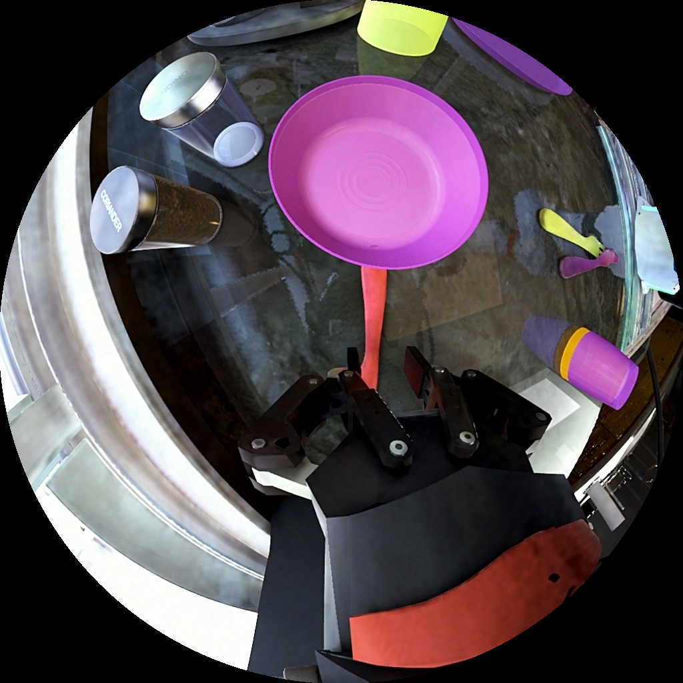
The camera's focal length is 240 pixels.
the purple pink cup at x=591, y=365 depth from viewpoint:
157 mm.
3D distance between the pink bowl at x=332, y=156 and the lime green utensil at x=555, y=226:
219 mm.
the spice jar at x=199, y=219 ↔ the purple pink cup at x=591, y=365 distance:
387 mm.
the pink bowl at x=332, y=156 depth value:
126 mm.
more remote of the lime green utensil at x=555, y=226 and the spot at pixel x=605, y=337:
The spot at pixel x=605, y=337.
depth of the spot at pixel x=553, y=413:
240 mm.
